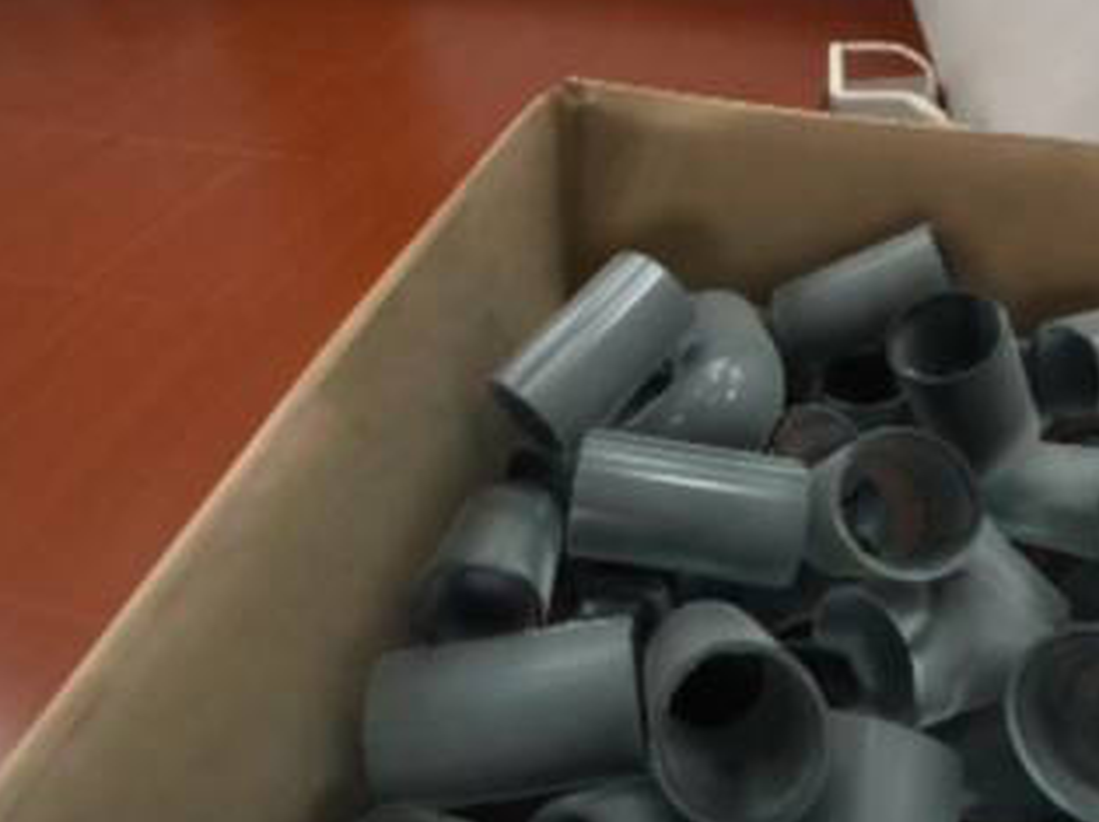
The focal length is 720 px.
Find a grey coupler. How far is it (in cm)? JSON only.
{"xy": [936, 473], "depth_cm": 14.5}
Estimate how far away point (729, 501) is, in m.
0.148
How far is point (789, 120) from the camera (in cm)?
20.5
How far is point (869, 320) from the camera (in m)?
0.202
